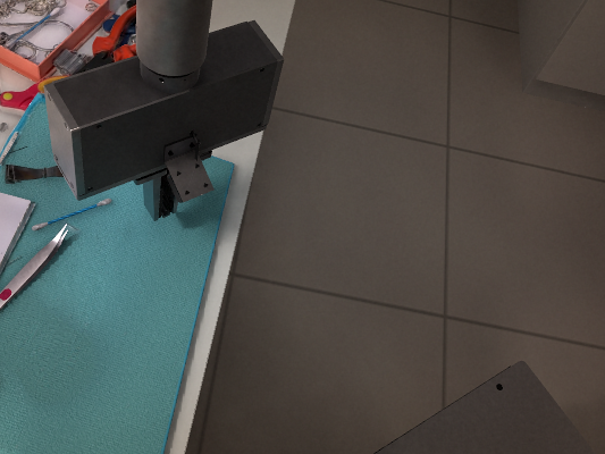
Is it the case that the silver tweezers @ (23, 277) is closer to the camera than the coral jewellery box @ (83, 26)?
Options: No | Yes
Yes
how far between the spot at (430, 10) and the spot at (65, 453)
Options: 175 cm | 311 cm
175 cm
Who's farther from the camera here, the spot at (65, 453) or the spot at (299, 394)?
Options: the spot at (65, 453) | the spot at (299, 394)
the spot at (299, 394)
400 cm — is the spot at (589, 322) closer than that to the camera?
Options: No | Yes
Yes
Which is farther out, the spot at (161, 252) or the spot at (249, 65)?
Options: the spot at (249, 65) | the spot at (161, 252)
the spot at (161, 252)
